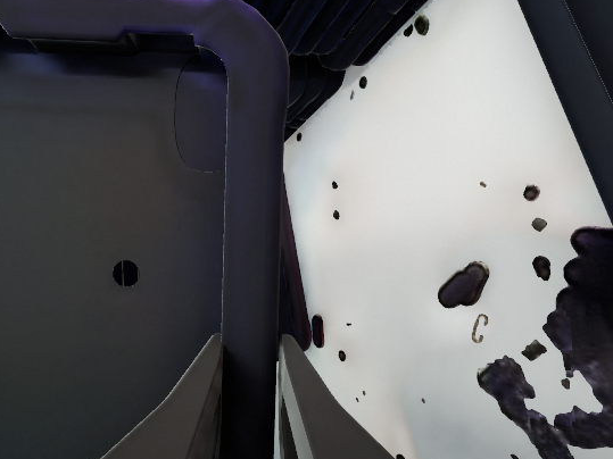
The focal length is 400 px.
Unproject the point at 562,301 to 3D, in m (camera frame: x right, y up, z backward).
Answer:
(0.125, -0.036, -0.209)

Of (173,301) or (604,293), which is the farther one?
(604,293)

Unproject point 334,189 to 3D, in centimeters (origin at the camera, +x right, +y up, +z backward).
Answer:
(2.3, 3.6, -35.7)

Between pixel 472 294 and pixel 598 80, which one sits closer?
pixel 598 80

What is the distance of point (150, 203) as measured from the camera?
0.10 meters

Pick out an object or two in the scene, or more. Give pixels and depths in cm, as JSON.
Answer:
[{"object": "black offcut", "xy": [456, 293], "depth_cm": 25.4}]

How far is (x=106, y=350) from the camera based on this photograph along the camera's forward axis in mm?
104

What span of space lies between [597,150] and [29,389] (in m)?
0.19

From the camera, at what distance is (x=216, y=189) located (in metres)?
0.11

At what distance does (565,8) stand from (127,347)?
0.18m

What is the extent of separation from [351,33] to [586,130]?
195mm

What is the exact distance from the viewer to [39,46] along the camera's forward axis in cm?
9.6

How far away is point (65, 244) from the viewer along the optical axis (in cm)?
10.1

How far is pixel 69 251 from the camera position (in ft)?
0.33

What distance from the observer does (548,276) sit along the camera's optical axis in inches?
8.46

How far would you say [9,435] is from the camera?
10.1 centimetres

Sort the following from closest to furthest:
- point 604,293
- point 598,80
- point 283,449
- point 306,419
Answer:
point 306,419, point 283,449, point 598,80, point 604,293

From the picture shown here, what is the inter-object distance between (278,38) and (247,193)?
0.123 ft
